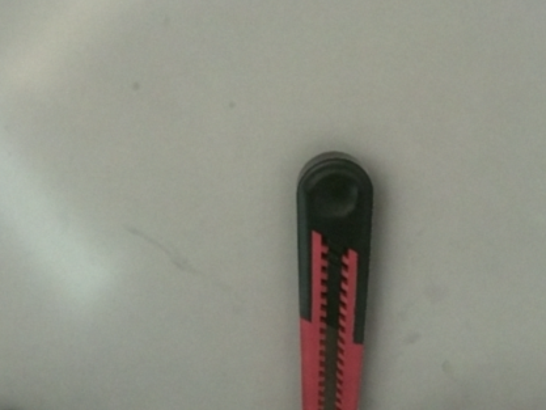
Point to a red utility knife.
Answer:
(337, 194)

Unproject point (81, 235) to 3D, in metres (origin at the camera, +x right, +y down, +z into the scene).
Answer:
(-0.075, 0.011, 0.186)

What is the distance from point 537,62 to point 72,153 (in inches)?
6.63

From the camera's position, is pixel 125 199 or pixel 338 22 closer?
pixel 338 22

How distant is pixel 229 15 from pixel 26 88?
8.1 cm

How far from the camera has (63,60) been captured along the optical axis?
16.4 cm

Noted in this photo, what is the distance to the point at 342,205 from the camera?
15.8 centimetres

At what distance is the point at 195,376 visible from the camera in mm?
203

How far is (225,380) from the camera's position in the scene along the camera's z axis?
0.661 ft

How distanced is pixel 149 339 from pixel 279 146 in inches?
3.88

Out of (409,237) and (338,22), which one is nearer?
(338,22)

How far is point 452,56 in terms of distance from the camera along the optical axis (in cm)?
15.0

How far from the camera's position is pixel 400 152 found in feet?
0.534

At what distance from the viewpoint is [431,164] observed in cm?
16.3

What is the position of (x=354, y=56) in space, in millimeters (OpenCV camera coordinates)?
(26, -48, 154)

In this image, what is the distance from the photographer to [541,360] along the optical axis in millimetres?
184

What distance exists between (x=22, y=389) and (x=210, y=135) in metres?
0.166

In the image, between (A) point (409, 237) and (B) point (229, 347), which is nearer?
(A) point (409, 237)
